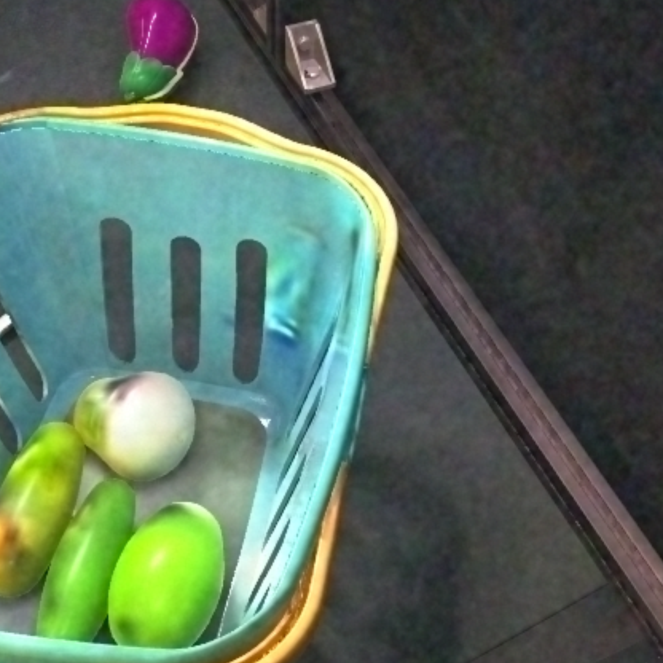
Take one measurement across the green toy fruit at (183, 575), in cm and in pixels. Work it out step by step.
True size: about 4.3 cm
Endpoints: (113, 575), (222, 575)
Apparent size = 222 - 113 = 109 px
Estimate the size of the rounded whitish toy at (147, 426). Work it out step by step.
True size: about 5.1 cm
Endpoints: (97, 381), (183, 458)
Apparent size = sqrt((183 - 97)^2 + (458 - 381)^2) = 115 px
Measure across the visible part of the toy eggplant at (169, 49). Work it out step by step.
True size: about 3.5 cm
Endpoints: (130, 46), (192, 52)
Apparent size = sqrt((192 - 130)^2 + (52 - 46)^2) = 62 px
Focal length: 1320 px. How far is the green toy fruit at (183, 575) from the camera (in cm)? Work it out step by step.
Distance = focal length * true size / apparent size = 1320 * 4.3 / 109 = 52.1 cm
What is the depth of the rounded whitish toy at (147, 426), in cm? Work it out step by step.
Distance = focal length * true size / apparent size = 1320 * 5.1 / 115 = 58.5 cm
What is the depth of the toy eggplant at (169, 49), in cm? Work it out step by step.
Distance = focal length * true size / apparent size = 1320 * 3.5 / 62 = 74.5 cm
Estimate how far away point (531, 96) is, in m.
0.568
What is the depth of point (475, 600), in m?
0.588
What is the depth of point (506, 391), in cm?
63.7
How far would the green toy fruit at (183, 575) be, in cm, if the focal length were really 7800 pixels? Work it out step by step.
Distance = focal length * true size / apparent size = 7800 * 4.3 / 109 = 307.7 cm
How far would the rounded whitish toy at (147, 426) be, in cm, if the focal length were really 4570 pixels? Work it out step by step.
Distance = focal length * true size / apparent size = 4570 * 5.1 / 115 = 202.7 cm
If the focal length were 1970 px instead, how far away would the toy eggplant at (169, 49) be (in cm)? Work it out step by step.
Distance = focal length * true size / apparent size = 1970 * 3.5 / 62 = 111.2 cm
